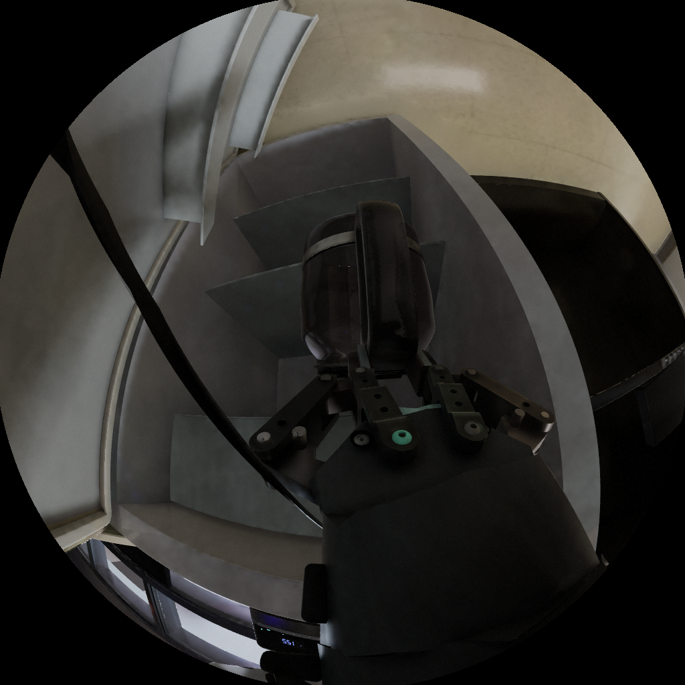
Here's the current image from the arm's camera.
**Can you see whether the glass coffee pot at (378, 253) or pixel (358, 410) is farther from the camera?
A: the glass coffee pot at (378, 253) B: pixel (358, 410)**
A

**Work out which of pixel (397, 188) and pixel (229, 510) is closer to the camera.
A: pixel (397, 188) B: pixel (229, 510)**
B

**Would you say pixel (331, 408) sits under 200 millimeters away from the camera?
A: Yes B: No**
A

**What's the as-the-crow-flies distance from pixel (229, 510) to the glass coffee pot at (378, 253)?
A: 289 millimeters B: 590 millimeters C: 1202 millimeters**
A

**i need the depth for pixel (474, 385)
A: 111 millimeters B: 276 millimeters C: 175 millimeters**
A

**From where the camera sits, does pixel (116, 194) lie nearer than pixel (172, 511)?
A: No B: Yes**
B

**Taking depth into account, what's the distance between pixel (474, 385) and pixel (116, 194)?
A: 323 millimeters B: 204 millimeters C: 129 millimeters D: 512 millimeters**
A

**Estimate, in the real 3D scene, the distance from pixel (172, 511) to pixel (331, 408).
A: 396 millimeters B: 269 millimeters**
B

